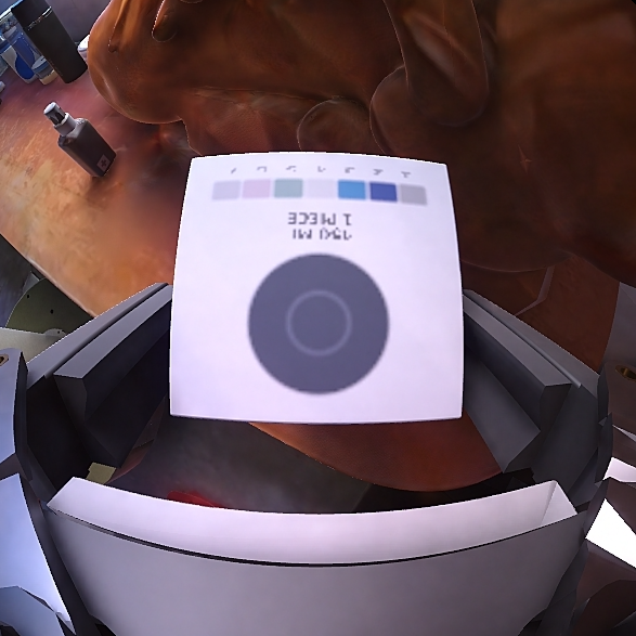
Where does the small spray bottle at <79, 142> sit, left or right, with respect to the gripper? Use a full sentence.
The lateral correction needed for the small spray bottle at <79, 142> is to the left.
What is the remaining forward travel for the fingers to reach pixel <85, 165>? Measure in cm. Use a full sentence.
Measured along the approach axis, the fingertips are short of pixel <85, 165> by 25.2cm.
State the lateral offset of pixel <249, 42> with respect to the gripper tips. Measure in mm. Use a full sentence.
Centering the tool tip on pixel <249, 42> calls for a sideways translation of 46mm left.
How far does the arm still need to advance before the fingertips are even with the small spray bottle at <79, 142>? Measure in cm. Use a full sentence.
Projected onto the approach axis, the distance from the fingertips to the small spray bottle at <79, 142> comes to 22.1cm.
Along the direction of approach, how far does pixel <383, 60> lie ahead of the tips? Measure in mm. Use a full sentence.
Along where the gripper points, the separation between its tips and pixel <383, 60> is 82mm.
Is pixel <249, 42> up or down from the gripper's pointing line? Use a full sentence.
In the gripper's own frame, pointing straight at pixel <249, 42> requires the gripper to move up.
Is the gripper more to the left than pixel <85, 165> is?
no
